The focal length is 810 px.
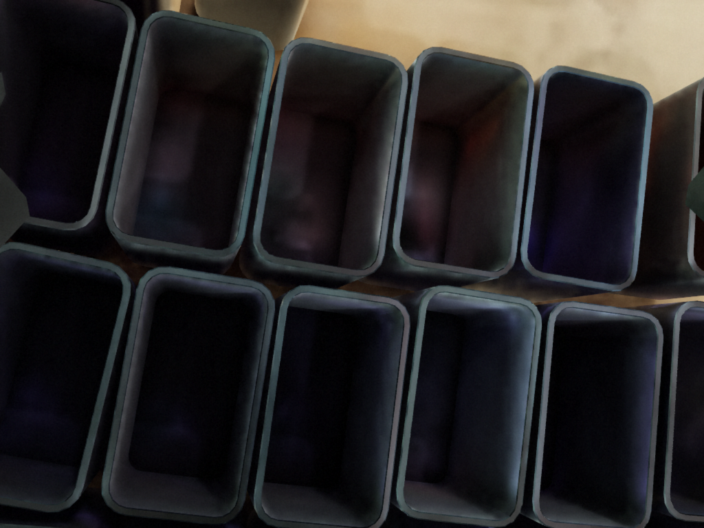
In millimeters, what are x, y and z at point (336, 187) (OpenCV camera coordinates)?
(-5, -23, 239)

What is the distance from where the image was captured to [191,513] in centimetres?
17.5

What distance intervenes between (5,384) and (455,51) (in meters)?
0.141

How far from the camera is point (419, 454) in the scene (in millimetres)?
236

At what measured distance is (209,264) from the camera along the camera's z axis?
196 millimetres

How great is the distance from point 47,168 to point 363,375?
4.08 inches

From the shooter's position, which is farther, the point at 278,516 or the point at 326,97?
the point at 326,97

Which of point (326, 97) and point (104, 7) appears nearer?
point (104, 7)

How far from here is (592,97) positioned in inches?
8.44

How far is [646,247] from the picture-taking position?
22.2 centimetres

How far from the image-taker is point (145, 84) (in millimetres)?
194

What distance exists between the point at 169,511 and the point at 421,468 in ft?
0.281

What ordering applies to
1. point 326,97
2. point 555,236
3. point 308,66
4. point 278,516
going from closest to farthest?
point 278,516 → point 308,66 → point 326,97 → point 555,236

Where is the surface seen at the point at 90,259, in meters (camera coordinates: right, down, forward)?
(-0.056, -0.001, 0.175)

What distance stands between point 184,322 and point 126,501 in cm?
6.1

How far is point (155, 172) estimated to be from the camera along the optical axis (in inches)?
9.04

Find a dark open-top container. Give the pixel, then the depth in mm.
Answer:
(189,129), 233 mm

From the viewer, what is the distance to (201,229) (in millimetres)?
230
